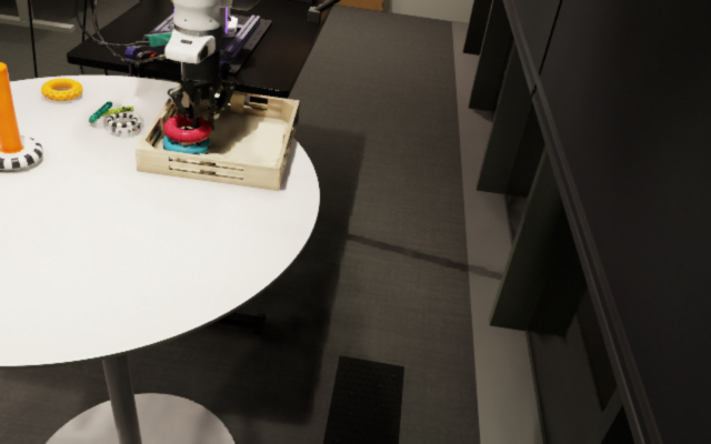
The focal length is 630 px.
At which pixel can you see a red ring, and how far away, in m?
(196,134), 1.275 m

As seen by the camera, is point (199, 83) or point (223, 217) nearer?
point (223, 217)

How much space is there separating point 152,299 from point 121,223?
20.4cm

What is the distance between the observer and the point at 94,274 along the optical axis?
3.308 ft

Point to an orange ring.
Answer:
(47, 86)

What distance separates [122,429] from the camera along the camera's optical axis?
1651mm

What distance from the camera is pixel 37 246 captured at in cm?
104.2

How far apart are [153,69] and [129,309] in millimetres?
902

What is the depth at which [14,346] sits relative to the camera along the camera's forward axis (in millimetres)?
878

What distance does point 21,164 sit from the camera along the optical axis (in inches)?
46.88

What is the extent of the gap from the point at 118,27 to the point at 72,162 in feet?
2.602

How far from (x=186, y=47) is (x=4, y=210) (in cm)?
42.9

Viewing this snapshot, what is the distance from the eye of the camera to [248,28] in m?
1.899

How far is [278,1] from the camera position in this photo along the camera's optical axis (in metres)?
2.277

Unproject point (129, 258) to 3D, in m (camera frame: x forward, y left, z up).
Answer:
(1.049, 0.376, -0.060)

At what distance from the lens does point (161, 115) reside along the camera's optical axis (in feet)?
4.358

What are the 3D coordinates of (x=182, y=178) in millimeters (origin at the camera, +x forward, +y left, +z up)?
(1251, 343, 87)

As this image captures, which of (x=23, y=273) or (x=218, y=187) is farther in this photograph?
(x=218, y=187)

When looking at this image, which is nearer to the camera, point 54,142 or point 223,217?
point 223,217
